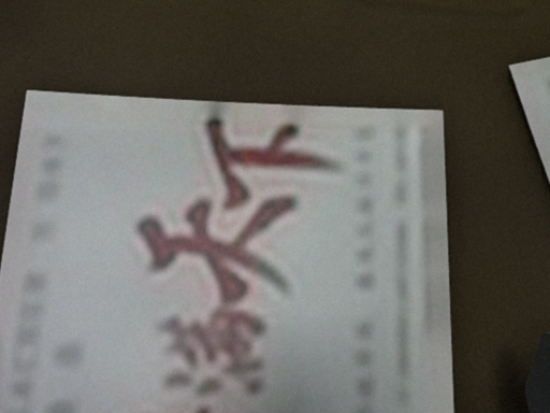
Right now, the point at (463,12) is 9.6 centimetres from the gripper tips.
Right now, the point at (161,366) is 2.5 centimetres from the gripper tips.
